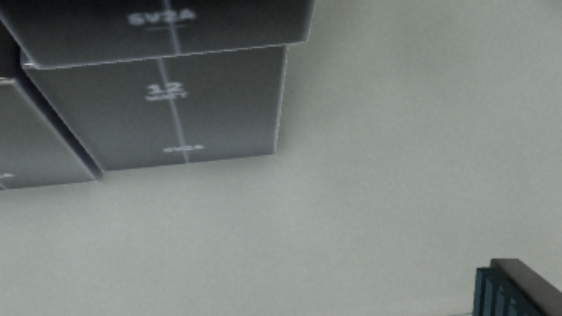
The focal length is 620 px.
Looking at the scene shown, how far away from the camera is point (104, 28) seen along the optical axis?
0.475 feet

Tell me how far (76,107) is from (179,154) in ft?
0.201

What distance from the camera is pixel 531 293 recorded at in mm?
95

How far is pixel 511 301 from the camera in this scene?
9.6cm

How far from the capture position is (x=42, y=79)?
0.170m

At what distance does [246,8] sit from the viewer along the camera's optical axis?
0.476 feet

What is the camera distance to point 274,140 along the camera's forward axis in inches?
9.58

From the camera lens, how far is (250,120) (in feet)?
0.721

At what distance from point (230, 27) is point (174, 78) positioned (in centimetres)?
3.5

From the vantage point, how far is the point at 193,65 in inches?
6.85

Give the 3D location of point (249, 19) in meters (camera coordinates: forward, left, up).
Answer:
(0.150, 0.008, 0.034)

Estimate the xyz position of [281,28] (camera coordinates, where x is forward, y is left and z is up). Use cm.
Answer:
(15.7, 0.0, 3.3)

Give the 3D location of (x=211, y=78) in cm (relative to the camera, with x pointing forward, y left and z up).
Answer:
(18.3, 2.1, 2.4)

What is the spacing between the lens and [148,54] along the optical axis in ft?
0.525
